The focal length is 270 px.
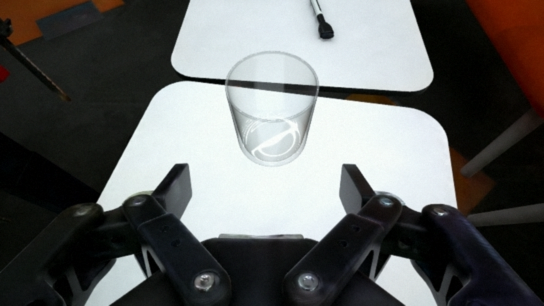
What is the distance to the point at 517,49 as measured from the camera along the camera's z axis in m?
0.696

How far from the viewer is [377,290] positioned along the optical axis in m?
0.074

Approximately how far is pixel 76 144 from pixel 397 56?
3.766ft

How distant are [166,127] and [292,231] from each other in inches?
7.38

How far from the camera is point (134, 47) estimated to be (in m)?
1.313

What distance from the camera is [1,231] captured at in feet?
2.890

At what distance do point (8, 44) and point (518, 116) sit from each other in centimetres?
155.9

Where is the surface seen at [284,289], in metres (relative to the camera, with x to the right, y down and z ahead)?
(0.003, 0.033, 0.066)

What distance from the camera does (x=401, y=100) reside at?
115.3cm

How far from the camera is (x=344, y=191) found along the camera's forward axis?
0.478ft

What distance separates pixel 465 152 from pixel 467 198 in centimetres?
19.3

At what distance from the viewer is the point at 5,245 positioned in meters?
0.859

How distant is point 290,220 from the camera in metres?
0.265

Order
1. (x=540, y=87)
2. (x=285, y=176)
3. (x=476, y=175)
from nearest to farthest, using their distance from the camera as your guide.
(x=285, y=176) → (x=540, y=87) → (x=476, y=175)

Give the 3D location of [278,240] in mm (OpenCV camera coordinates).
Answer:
(2, 30, 92)

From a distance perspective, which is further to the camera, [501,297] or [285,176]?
[285,176]

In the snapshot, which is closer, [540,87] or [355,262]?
[355,262]
